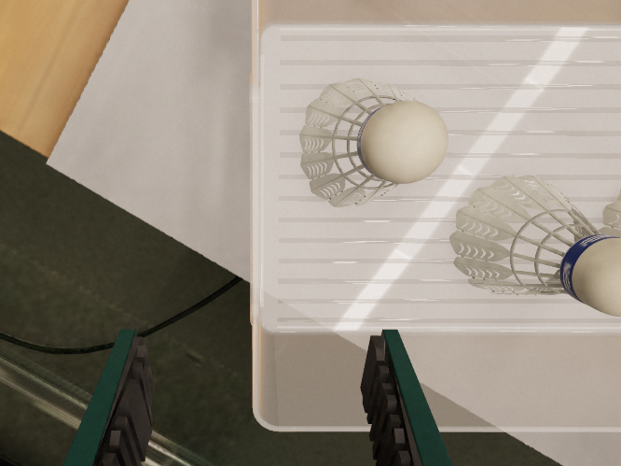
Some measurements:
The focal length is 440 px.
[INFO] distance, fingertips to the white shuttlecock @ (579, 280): 4.5in
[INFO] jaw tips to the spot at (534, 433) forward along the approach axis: 2.1in
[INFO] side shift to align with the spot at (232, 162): 0.5in left
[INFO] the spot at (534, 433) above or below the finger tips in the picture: below
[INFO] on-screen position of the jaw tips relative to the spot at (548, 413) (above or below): above
